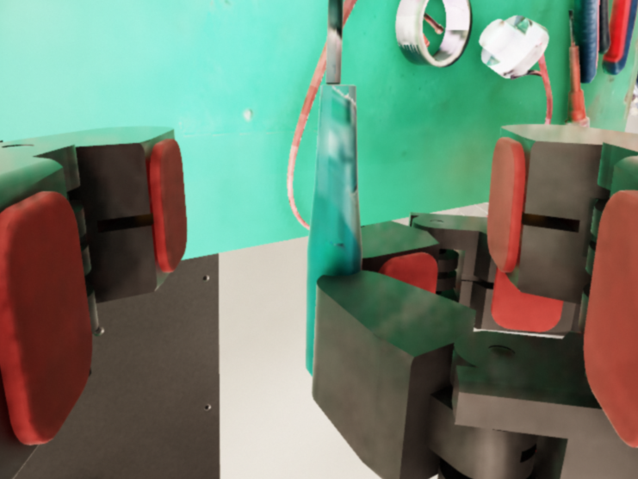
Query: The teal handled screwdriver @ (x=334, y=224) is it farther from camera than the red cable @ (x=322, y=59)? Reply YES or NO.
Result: NO
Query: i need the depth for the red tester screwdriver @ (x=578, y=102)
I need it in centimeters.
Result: 47.6
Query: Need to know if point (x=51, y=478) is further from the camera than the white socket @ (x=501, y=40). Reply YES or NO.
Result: YES
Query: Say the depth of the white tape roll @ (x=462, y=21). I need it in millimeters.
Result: 352
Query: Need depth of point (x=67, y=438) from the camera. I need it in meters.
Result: 0.670
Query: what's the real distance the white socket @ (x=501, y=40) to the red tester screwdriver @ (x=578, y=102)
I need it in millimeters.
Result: 152
